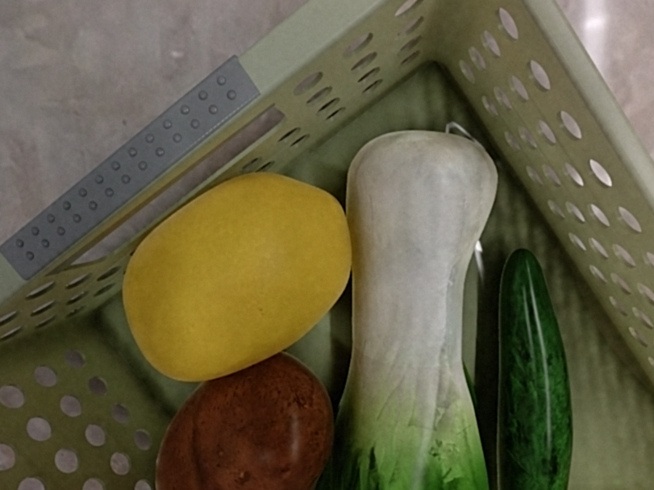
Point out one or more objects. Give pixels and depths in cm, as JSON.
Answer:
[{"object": "yellow lemon", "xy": [234, 302], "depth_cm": 13.0}]

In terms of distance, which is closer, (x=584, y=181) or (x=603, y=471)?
(x=584, y=181)

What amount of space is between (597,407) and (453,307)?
95 mm

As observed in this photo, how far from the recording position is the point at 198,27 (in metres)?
0.192

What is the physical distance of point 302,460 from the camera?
14.9 centimetres

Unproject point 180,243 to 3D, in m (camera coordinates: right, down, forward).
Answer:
(-0.042, 0.000, 0.134)

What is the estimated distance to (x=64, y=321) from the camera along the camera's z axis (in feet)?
0.643

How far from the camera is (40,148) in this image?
0.209 metres

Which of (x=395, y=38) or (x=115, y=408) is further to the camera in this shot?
(x=115, y=408)

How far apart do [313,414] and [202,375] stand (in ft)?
0.129

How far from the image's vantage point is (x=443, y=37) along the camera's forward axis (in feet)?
0.500

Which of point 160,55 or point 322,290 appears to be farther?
point 160,55

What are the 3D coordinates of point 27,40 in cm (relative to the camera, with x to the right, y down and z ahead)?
(-12.5, -8.5, 20.2)

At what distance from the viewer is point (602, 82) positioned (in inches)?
3.87

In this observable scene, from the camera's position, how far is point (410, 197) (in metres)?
0.139

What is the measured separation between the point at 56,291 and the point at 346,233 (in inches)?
3.71

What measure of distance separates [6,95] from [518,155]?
214mm

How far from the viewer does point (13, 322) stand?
0.152 meters
